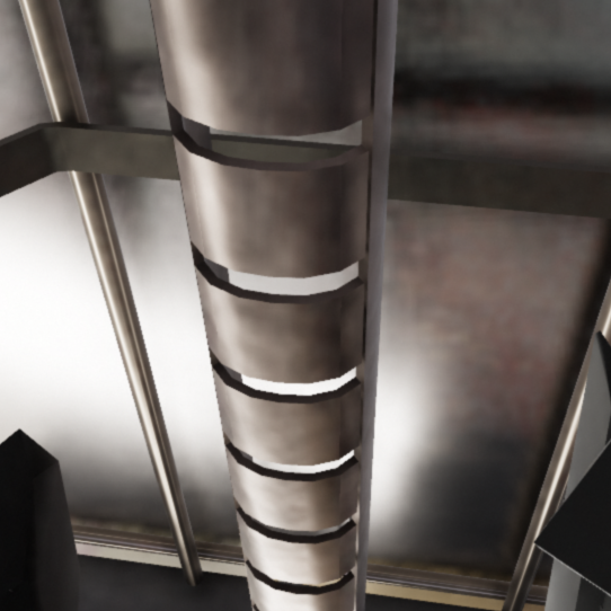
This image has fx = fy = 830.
Estimate the left/right move needed to align the gripper with pixel (42, 426). Answer in a sentence.
=> My estimate is 6.7 cm left.
